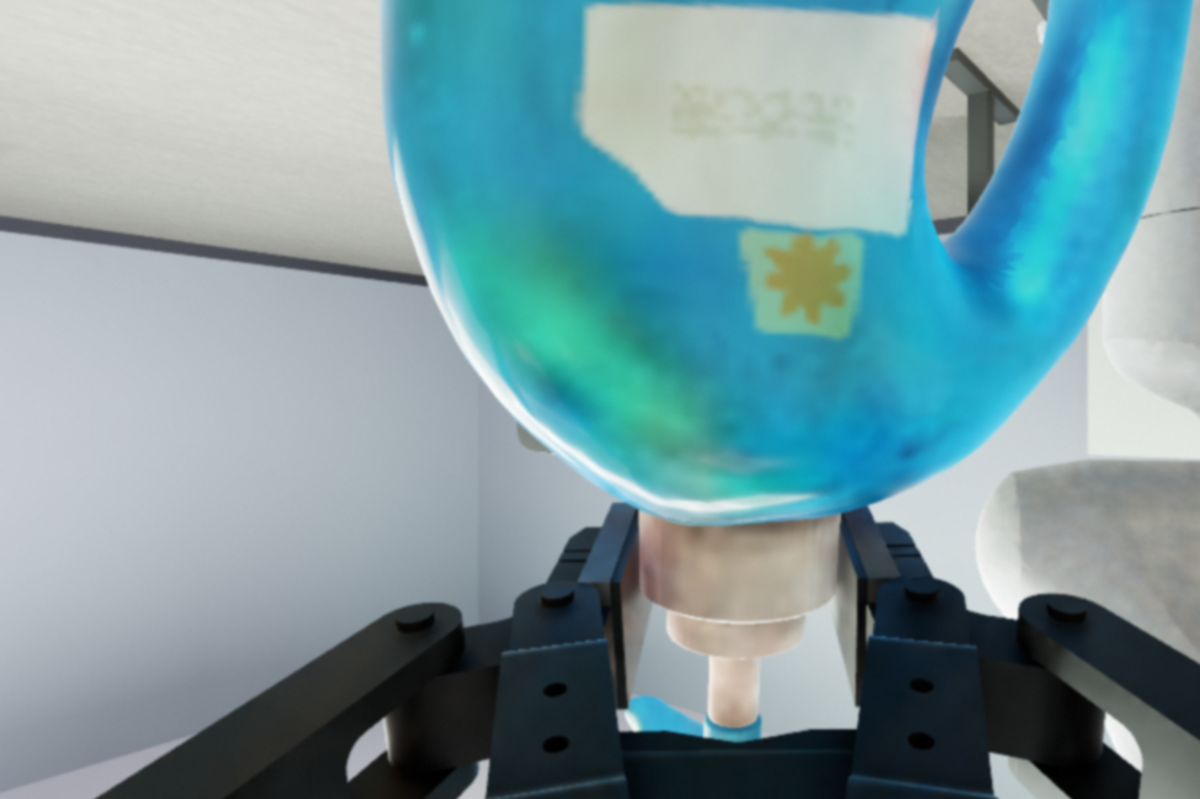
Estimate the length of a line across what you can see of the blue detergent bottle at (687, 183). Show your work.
Real span ≈ 12.2 cm
Opposite edges: (395, 183), (1153, 183)
Apparent span = 1153 − 395 = 758 px
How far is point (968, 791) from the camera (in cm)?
6.8
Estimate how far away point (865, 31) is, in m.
0.10
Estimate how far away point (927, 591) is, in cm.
11.0
